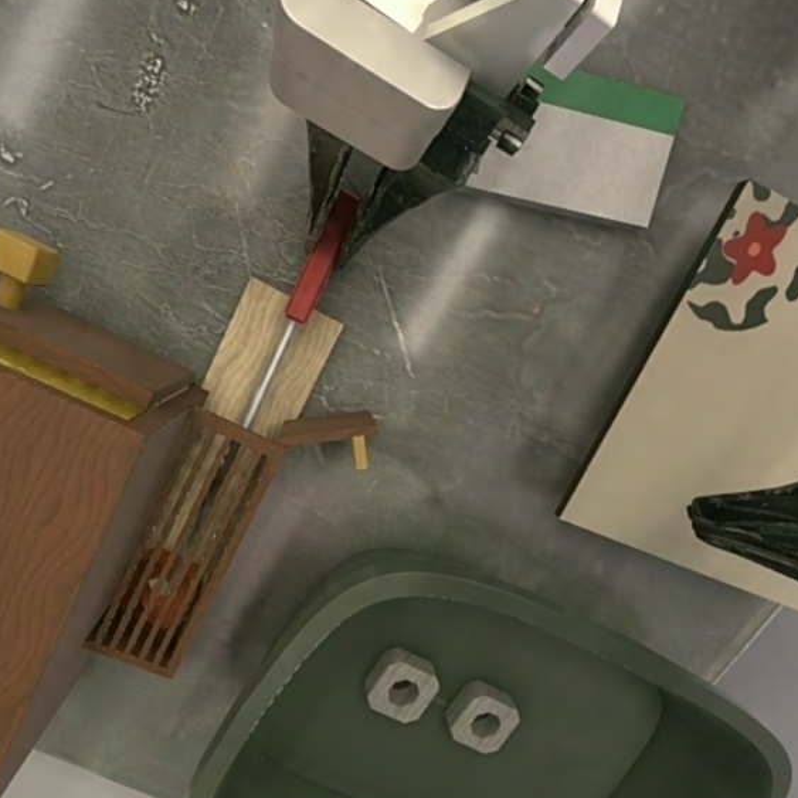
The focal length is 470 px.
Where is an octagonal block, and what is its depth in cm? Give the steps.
Position in the image: (496, 725)
Opposite edges: (452, 702), (511, 732)
Size in pixels = √((511 − 452)² + (732 − 702)²) = 66 px
Real size ≈ 4.5 cm
Depth = focal length × real size ÷ size in pixels = 470 × 4.5 ÷ 66 = 32.0 cm
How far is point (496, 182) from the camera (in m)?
0.263
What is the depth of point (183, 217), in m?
0.267
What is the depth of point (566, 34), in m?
0.089
